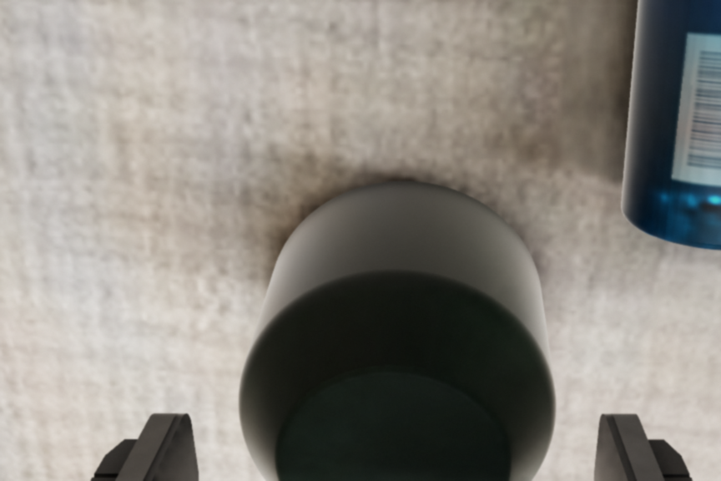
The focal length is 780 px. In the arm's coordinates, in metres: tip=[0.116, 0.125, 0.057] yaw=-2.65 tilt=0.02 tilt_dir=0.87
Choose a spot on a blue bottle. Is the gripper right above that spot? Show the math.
Blue bottle: pixel (685, 179)
Spot straight below the gripper: (406, 313)
Gap right in the picture ≈ 0.061 m
Gap up in the picture ≈ 0.052 m
Picture right, in the arm's axes = (cos(yaw), sin(yaw)) = (cos(-2.65), sin(-2.65)) = (-0.882, -0.472)
Picture up, in the arm's axes = (-sin(yaw), cos(yaw)) = (0.472, -0.882)
Move = gap right × picture right + gap up × picture up = 0.061 × (-0.882, -0.472) + 0.052 × (0.472, -0.882) = (-0.029, -0.075) m
New position = tip + move = (0.116, 0.125) + (-0.029, -0.075) = (0.087, 0.050) m
Length of the move = √((-0.029)² + (-0.075)²) = 0.080 m
Lined up (within 0.02 m)? 0.080 ≥ 0.02, so no
